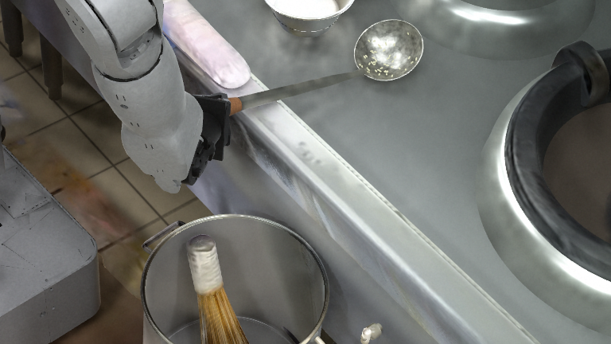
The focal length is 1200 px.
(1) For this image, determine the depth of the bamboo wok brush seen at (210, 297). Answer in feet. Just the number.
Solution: 6.7
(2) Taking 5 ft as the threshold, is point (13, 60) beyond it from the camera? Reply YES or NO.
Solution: YES
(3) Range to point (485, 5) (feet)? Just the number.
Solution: 7.1
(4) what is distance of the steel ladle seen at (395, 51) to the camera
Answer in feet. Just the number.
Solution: 7.2
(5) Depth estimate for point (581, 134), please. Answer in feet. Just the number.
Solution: 6.8
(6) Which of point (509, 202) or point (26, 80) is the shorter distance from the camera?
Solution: point (509, 202)
